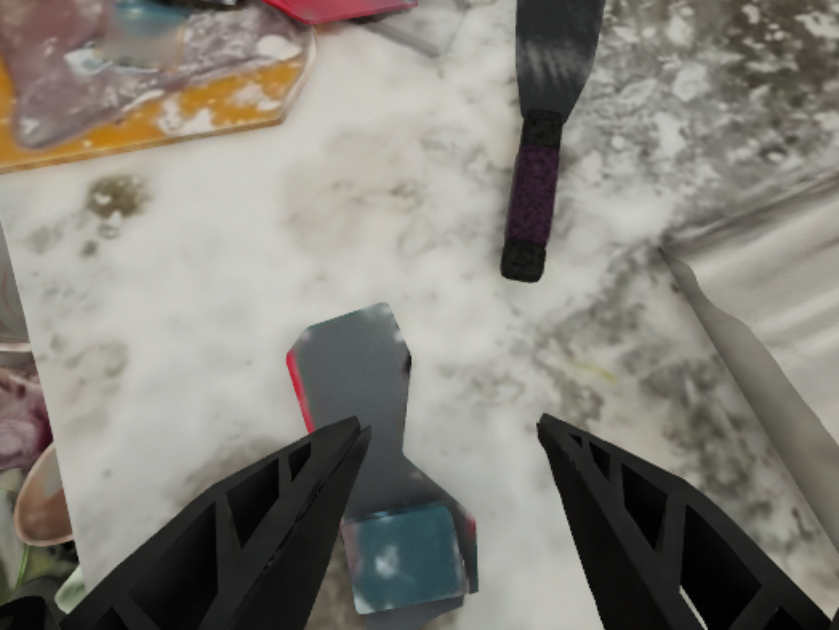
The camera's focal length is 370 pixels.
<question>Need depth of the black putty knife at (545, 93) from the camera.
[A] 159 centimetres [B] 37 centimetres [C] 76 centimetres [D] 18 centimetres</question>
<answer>D</answer>
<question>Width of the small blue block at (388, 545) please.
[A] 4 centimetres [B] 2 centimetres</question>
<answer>A</answer>
